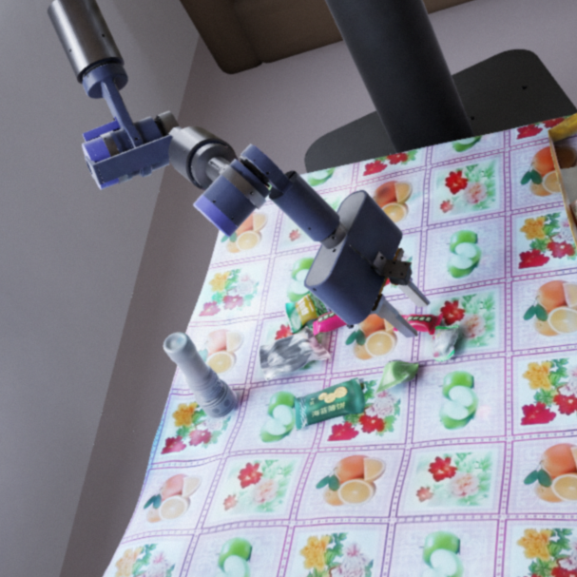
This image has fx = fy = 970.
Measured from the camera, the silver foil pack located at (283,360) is 1.36 meters away.
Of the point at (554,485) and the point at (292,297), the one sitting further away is the point at (292,297).
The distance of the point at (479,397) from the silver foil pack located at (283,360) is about 0.29 meters.
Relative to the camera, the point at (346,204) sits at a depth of 1.27 meters.
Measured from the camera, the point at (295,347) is 1.37 meters away.
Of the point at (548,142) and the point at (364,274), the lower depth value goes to the point at (364,274).
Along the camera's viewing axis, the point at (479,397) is 1.22 meters out.
